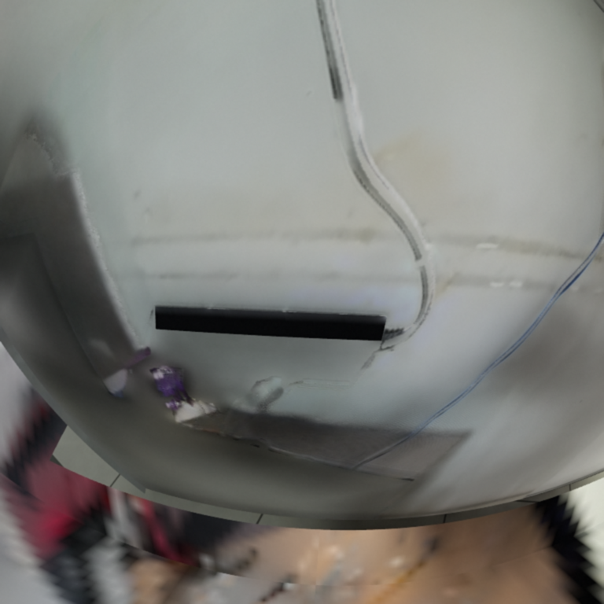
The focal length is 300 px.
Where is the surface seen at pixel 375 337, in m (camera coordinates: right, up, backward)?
(0.076, -0.037, -0.307)

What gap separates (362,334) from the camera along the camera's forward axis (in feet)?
1.002

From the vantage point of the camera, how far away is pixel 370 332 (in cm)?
30.3

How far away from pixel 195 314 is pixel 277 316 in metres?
0.090

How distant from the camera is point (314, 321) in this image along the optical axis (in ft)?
0.986

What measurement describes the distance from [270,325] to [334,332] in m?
0.066

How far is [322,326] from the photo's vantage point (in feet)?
0.998

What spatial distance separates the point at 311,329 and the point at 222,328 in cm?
9.5

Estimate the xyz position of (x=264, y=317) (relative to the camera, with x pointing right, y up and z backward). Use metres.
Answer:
(-0.038, -0.015, -0.304)

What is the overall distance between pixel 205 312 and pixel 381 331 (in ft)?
0.600

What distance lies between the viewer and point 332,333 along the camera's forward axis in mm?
308

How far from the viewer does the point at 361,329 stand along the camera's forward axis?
11.86 inches

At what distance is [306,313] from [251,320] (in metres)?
0.058

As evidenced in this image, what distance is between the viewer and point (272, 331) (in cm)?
31.4

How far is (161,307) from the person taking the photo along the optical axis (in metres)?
0.310

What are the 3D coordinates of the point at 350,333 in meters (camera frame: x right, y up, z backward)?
(0.049, -0.032, -0.306)

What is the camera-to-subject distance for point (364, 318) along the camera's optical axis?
0.293 meters
